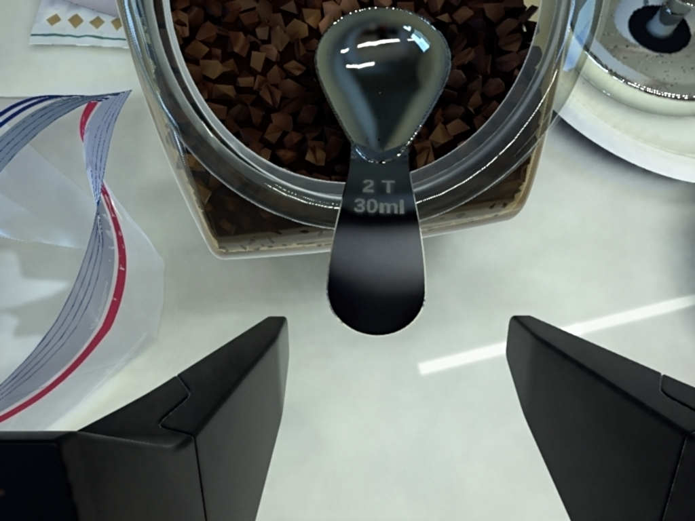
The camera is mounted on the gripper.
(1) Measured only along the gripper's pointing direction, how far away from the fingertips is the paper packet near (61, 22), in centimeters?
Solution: About 24.7 centimeters.
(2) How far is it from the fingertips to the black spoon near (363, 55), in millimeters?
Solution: About 122 millimeters.
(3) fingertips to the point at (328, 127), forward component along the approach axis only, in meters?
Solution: About 0.092 meters.
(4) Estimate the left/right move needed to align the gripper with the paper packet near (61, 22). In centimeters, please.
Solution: 19.1 centimeters left.
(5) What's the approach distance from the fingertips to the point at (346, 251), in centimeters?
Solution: About 3.5 centimeters.
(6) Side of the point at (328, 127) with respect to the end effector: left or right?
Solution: Left.
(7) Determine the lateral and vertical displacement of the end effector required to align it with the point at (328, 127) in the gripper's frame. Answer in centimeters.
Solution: 1.8 centimeters left / 3.7 centimeters up.
